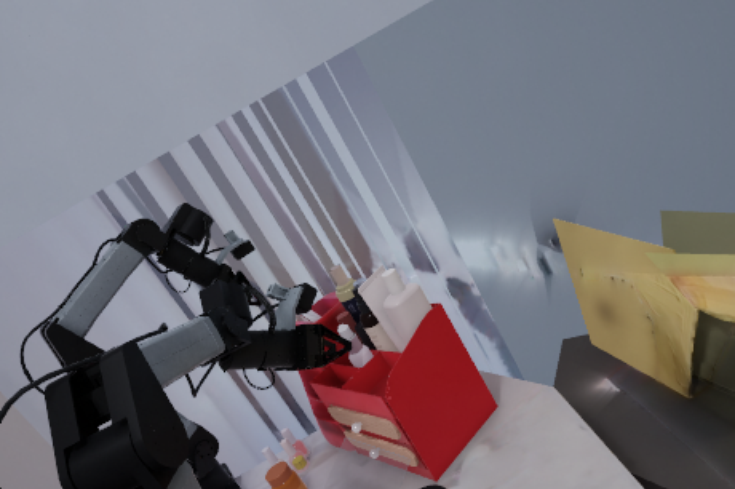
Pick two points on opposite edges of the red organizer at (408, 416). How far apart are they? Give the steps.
Physical span ≈ 23.0 cm
Opposite edges: (374, 350), (439, 477)
Span in pixels = sqrt((439 - 374)^2 + (477 - 350)^2) = 143 px
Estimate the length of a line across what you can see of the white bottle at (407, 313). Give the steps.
Physical span ≈ 6.4 cm
Opposite edges: (393, 322), (428, 301)
Span in pixels = sqrt((428 - 393)^2 + (322 - 301)^2) = 41 px
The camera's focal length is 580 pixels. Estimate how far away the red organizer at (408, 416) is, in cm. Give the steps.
Distance from the camera = focal length * physical span / span in pixels = 580 * 23.0 / 143 = 93.3 cm
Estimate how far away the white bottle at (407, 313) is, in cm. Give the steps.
Distance from the camera = focal length * physical span / span in pixels = 580 * 6.4 / 41 = 90.5 cm
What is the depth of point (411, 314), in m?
0.88
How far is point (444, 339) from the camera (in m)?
0.92
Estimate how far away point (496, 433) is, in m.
0.93
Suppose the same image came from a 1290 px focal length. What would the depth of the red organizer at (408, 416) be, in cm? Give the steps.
Distance from the camera = focal length * physical span / span in pixels = 1290 * 23.0 / 143 = 207.5 cm
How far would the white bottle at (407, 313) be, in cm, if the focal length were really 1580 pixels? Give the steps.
Distance from the camera = focal length * physical span / span in pixels = 1580 * 6.4 / 41 = 246.6 cm
